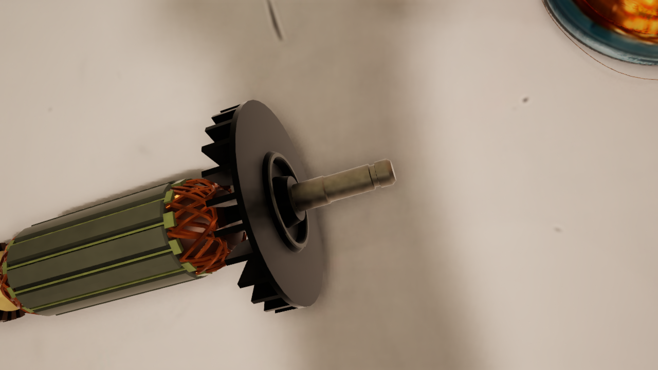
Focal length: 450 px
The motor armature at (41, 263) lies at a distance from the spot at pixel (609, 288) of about 17.0 centimetres.
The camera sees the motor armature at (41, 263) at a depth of 12.7 centimetres.
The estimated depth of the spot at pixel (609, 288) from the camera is 14.0 centimetres.
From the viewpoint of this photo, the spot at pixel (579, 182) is 14.9 centimetres away.
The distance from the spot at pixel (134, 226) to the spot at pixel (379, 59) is 10.3 centimetres.
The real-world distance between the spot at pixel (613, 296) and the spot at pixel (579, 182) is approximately 3.7 centimetres.
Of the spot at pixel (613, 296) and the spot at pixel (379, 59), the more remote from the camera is the spot at pixel (379, 59).
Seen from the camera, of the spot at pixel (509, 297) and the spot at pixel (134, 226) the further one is the spot at pixel (509, 297).
